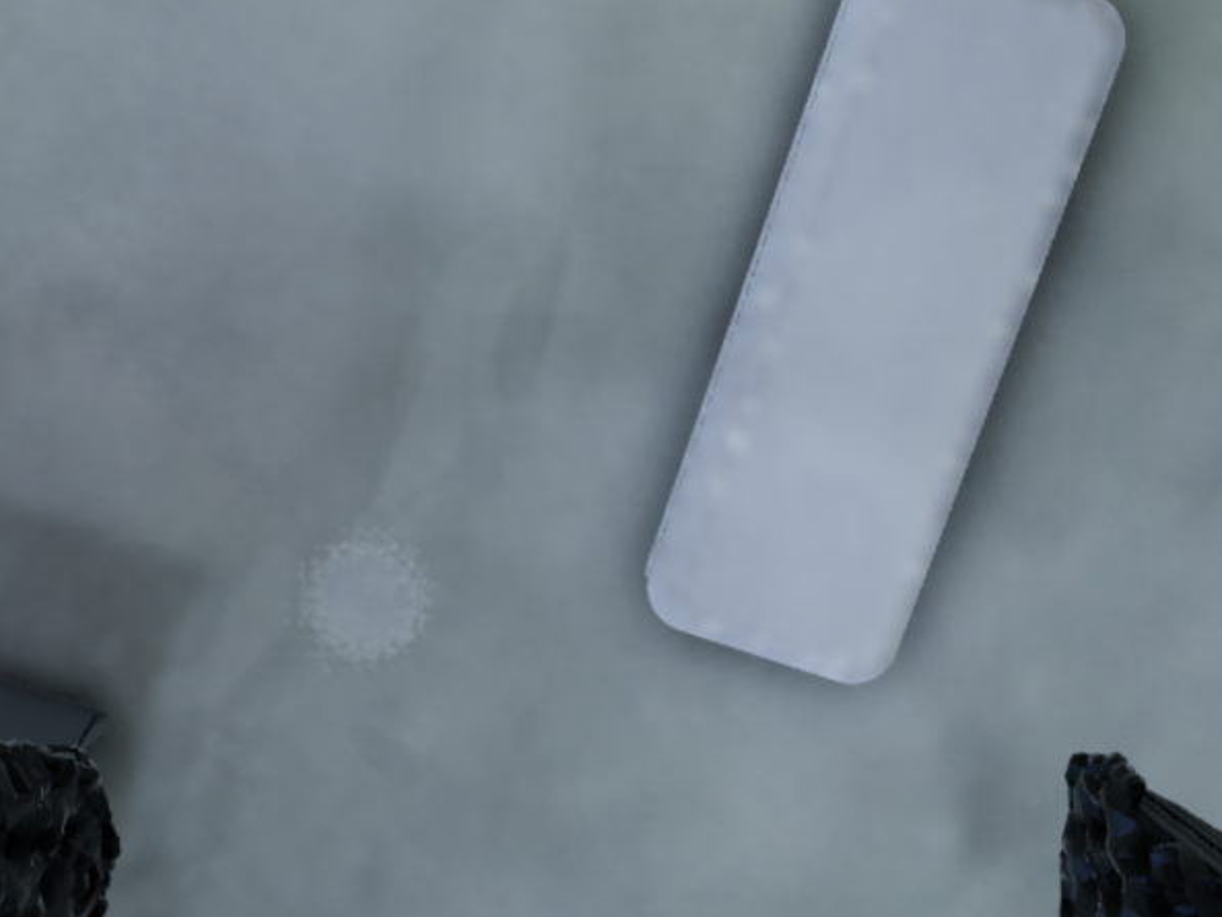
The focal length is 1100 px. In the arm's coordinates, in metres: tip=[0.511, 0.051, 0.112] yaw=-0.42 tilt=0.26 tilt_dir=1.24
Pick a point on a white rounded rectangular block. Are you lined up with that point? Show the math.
White rounded rectangular block: pixel (889, 209)
Where the gripper would land: (617, 475)
Gap right in the image ≈ 0.046 m
Gap up in the image ≈ 0.053 m
Image right, in the arm's axes = (cos(yaw), sin(yaw)) = (cos(-0.42), sin(-0.42)) = (0.913, -0.408)
Image up, in the arm's axes = (-sin(yaw), cos(yaw)) = (0.408, 0.913)
Move = gap right × image right + gap up × image up = 0.046 × (0.913, -0.408) + 0.053 × (0.408, 0.913) = (0.064, 0.030) m
New position = tip + move = (0.511, 0.051) + (0.064, 0.030) = (0.575, 0.081) m
Distance to move = √(0.064² + 0.030²) = 0.071 m
Lined up (within 0.02 m)? 0.071 ≥ 0.02, so no
